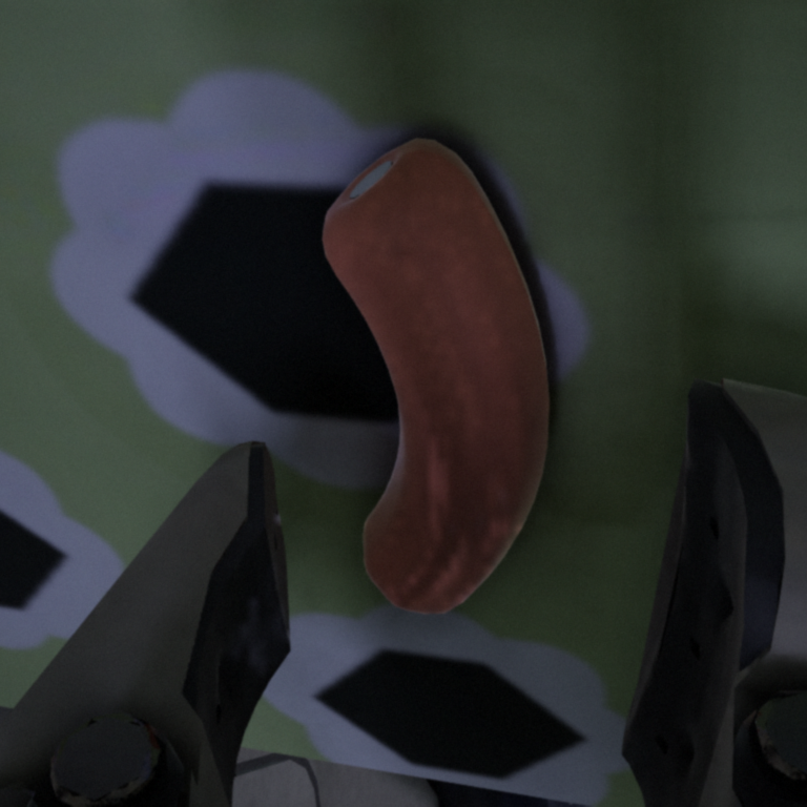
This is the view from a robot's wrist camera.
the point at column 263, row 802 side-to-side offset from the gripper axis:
left: 3 inches
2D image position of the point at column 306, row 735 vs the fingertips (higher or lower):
lower
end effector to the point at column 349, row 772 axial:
6 inches
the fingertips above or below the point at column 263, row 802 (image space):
above
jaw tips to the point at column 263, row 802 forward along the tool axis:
4 inches
